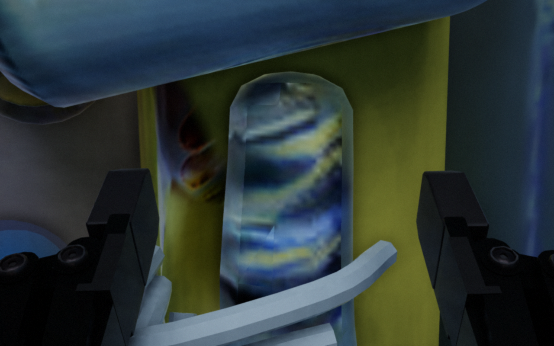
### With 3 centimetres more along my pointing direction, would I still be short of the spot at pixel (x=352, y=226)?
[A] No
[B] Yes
A

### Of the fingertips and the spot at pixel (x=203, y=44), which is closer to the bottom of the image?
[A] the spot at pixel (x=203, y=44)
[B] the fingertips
B

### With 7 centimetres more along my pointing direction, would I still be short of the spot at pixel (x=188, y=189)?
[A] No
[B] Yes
A

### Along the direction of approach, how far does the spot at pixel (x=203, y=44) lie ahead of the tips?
1.1 centimetres.

